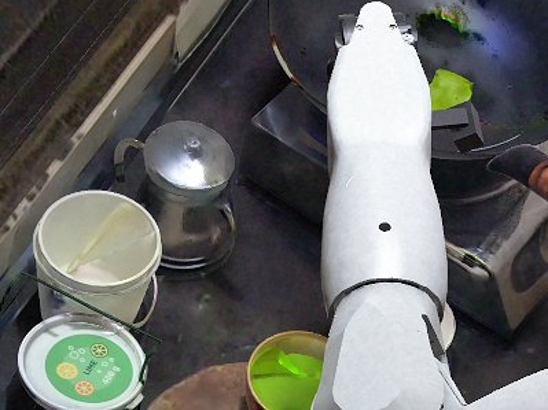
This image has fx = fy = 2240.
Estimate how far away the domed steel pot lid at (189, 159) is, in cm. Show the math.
True size ≈ 9.6 cm
Edge pixels: (144, 148), (233, 170)
Size in the image = √((233 - 144)² + (170 - 148)²) = 92 px
Distance = focal length × true size / size in the image = 2240 × 9.6 / 92 = 233.7 cm
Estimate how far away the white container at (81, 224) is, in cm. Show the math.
True size ≈ 12.4 cm
Edge pixels: (38, 242), (160, 242)
Size in the image = 160 - 38 = 122 px
Distance = focal length × true size / size in the image = 2240 × 12.4 / 122 = 227.7 cm
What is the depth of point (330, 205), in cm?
188.8
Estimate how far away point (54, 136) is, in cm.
239.3
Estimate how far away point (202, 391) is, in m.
2.250
